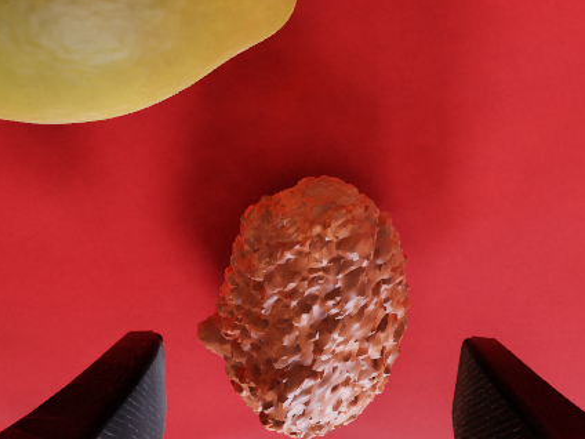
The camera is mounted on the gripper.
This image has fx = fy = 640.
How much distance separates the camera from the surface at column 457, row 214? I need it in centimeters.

13 centimeters.

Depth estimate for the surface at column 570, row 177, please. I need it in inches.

5 inches.

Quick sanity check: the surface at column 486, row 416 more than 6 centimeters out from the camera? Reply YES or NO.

YES.

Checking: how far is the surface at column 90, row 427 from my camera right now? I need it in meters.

0.09 meters.

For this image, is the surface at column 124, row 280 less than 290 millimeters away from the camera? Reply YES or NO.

YES.

